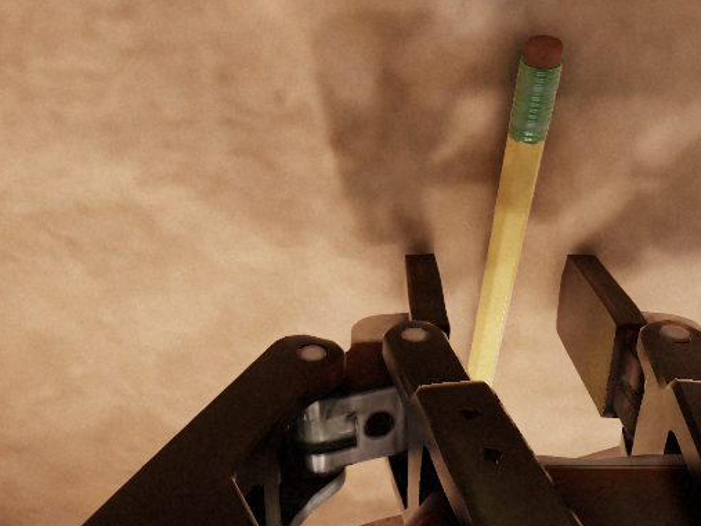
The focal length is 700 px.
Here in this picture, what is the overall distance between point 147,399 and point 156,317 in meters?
0.032

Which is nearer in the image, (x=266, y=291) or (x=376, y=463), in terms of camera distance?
(x=266, y=291)

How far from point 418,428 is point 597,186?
77mm

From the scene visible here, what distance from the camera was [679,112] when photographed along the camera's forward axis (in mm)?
139

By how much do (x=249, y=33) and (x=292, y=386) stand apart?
2.57 inches

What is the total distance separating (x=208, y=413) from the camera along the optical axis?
10.5cm

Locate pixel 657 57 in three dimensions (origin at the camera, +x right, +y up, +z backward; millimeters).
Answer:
(58, 39, -131)

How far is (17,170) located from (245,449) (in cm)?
8.4

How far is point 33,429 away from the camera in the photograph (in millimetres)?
210

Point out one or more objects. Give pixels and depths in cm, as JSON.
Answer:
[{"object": "yellow pencil", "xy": [519, 182], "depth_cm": 14.2}]

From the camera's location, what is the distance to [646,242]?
16.1 cm

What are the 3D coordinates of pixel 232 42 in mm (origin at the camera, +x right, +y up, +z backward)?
(-22, 41, -130)

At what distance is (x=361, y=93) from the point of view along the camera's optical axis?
0.452 feet

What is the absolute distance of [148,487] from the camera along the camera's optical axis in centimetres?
9.0

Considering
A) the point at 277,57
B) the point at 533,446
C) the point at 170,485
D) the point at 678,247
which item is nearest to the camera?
the point at 170,485

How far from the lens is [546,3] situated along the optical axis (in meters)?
0.124

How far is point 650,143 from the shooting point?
143 millimetres

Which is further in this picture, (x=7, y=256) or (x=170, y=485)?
(x=7, y=256)
